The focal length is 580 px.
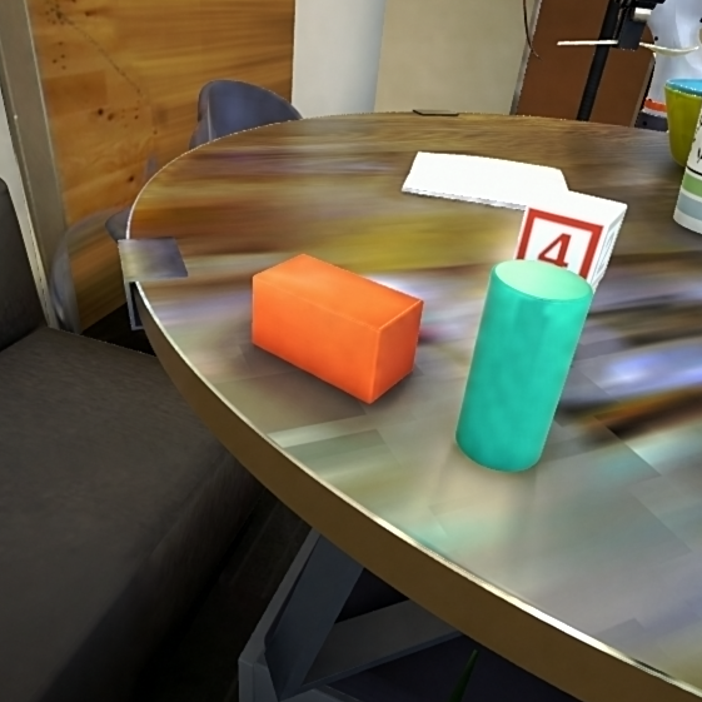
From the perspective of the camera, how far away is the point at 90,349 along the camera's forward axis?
4.650ft

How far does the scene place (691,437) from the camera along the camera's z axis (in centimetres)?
20.8

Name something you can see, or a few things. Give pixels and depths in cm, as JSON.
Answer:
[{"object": "green cylinder block", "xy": [496, 429], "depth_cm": 17.6}, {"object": "orange block", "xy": [337, 347], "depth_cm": 20.6}, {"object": "white paper napkin", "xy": [503, 182], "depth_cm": 46.1}]

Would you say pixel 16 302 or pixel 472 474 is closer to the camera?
pixel 472 474

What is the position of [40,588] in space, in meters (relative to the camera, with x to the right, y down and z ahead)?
(-0.461, 0.353, 0.864)

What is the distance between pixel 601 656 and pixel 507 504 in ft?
0.148

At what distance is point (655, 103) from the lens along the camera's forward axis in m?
1.013

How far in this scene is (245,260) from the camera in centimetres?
30.3

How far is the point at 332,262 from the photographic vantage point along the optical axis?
311mm

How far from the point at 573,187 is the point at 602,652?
0.416 m

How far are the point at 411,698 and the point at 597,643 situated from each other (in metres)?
0.472

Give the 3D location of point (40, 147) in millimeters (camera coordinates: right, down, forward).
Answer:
(-933, -614, 1741)

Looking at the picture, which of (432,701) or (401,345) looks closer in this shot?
(401,345)

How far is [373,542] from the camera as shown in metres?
0.170

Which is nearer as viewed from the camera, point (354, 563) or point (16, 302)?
point (354, 563)

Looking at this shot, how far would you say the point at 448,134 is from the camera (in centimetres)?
61.5

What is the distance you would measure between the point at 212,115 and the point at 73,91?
47.0cm

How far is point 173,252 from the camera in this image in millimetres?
300
